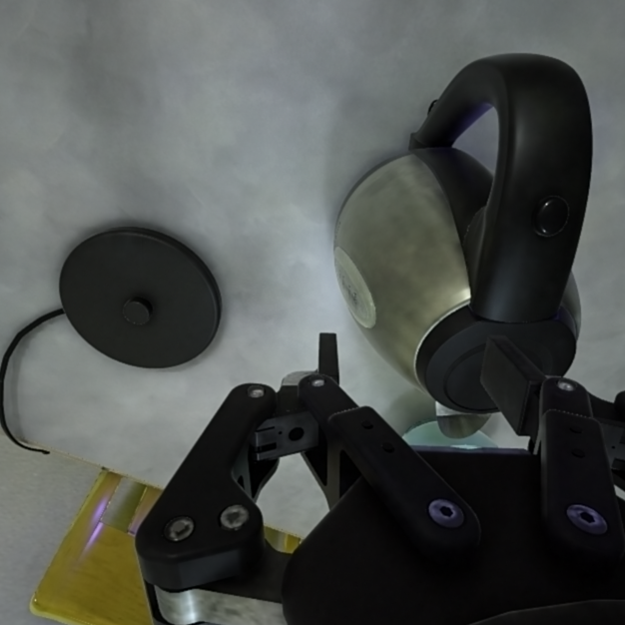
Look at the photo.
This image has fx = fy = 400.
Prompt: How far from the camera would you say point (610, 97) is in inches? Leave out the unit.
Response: 13.1

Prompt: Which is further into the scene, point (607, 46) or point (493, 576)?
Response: point (607, 46)

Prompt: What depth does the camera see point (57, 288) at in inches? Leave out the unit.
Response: 16.2

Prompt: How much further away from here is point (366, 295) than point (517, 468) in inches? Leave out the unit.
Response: 6.5

